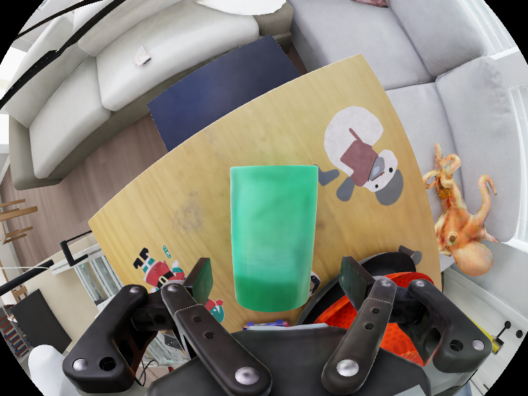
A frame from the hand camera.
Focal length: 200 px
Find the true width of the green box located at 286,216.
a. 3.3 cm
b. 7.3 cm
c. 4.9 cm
b
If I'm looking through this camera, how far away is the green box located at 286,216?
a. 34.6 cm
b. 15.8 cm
b
